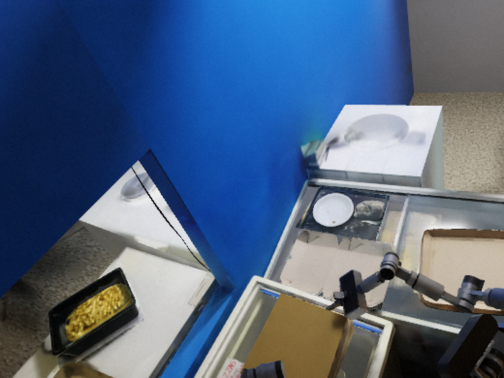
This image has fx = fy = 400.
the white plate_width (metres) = 0.21
